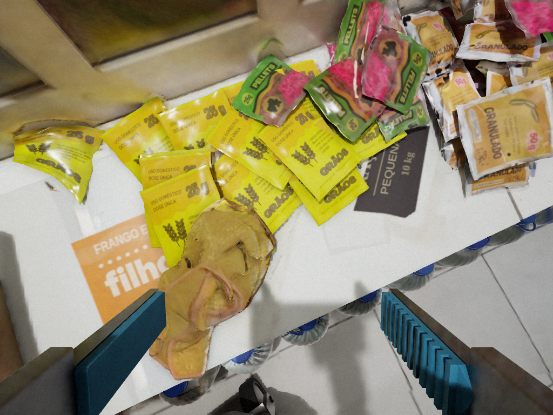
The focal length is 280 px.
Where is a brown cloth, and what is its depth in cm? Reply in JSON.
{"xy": [230, 276], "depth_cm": 28.5}
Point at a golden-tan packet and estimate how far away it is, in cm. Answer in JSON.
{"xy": [507, 126], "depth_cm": 31.5}
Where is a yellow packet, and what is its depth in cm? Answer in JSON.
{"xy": [309, 149], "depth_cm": 31.5}
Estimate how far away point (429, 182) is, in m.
0.353
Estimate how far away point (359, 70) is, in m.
0.327
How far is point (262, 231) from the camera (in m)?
0.293
